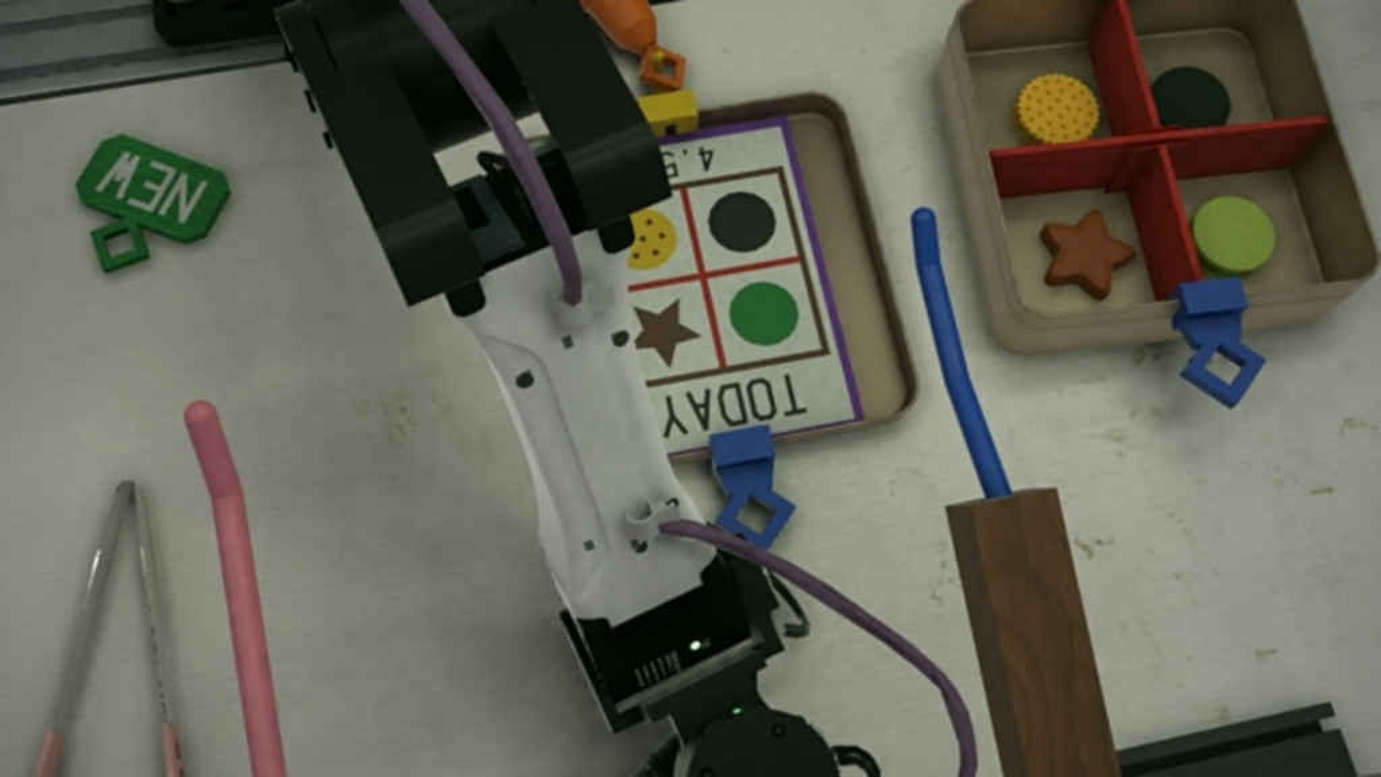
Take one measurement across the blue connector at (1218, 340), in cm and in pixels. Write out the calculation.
True size ≈ 6.4 cm
Edge pixels: (1208, 280), (1230, 409)
Size in the image = √((1230 - 1208)² + (409 - 280)²) = 131 px
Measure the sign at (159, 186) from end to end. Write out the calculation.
True size ≈ 6.4 cm
Edge pixels: (96, 210), (212, 168)
Size in the image = √((212 - 96)² + (210 - 168)²) = 123 px
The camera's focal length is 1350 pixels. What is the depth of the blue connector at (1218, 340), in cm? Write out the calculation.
Distance = focal length · true size / size in the image = 1350 · 6.4 / 131 = 66.0 cm
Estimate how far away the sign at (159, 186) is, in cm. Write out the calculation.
Distance = focal length · true size / size in the image = 1350 · 6.4 / 123 = 70.2 cm
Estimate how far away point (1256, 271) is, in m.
0.721
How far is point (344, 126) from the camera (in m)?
0.413
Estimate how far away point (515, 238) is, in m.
0.419
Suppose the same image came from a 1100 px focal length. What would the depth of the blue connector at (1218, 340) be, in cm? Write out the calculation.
Distance = focal length · true size / size in the image = 1100 · 6.4 / 131 = 53.7 cm
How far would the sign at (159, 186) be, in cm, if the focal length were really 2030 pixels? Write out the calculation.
Distance = focal length · true size / size in the image = 2030 · 6.4 / 123 = 105.6 cm
